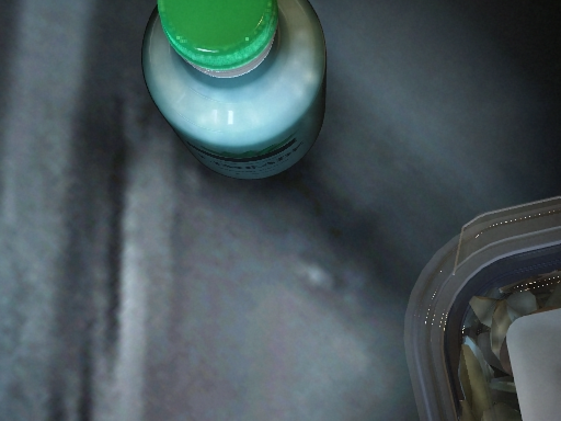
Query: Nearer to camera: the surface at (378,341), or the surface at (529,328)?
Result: the surface at (529,328)
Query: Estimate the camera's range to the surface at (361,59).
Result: 48.8 centimetres
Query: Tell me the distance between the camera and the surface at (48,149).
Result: 48.8 centimetres
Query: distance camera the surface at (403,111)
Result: 48.6 centimetres
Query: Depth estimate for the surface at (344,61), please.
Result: 48.8 centimetres
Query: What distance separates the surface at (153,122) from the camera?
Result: 48.8 centimetres
